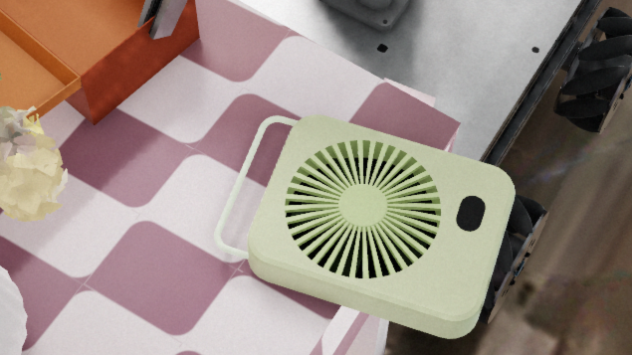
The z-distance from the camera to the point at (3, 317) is 768mm.
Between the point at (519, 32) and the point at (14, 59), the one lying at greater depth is the point at (519, 32).
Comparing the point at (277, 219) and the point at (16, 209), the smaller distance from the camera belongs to the point at (16, 209).
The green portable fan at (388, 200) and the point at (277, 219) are 82mm apart.
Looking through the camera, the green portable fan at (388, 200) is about 855mm away.
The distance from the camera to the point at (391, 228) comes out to 845mm.
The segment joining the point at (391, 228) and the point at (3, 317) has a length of 276mm.
